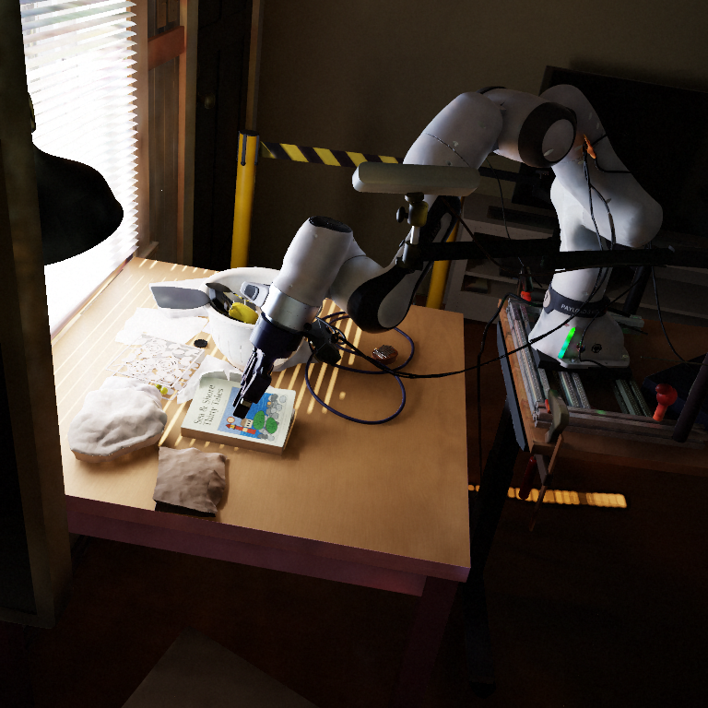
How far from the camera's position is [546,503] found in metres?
2.50

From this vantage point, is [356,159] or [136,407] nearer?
[136,407]

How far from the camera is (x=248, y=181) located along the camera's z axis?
88.30 inches

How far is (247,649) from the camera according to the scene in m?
1.87

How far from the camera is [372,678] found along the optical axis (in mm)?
1851

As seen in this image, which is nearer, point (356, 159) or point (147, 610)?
point (147, 610)

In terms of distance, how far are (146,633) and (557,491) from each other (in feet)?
4.70

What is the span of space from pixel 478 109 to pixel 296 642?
55.17 inches

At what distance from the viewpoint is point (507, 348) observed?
1766 mm

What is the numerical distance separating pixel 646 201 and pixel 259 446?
0.86m

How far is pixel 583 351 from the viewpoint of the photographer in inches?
62.08

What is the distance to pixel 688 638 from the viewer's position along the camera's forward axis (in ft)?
6.86

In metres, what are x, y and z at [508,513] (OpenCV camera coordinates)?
(0.511, 0.526, 2.433)

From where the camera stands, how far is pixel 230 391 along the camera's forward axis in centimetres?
144.9

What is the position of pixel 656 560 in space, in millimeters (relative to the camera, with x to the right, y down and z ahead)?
(963, 656, 2341)

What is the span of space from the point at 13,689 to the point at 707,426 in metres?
1.55

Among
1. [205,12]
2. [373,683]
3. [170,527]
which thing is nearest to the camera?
[170,527]
